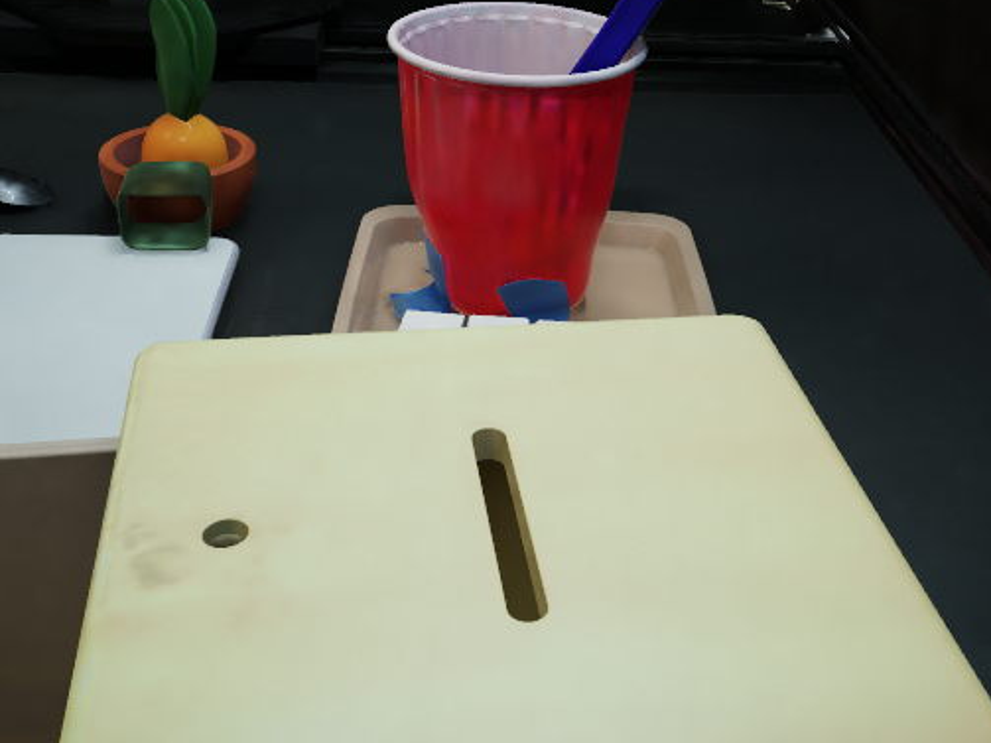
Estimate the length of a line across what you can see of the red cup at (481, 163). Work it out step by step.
True span ≈ 8.2 cm
Edges: (405, 163), (618, 163)
Span in pixels = 618 - 405 = 213 px
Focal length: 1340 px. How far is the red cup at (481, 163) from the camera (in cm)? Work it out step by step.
Depth = focal length · true span / span in pixels = 1340 · 8.2 / 213 = 51.6 cm
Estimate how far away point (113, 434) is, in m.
0.449
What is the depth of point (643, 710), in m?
0.217
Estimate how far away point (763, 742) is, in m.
0.213
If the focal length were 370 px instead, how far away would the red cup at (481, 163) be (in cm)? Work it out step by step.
Depth = focal length · true span / span in pixels = 370 · 8.2 / 213 = 14.2 cm
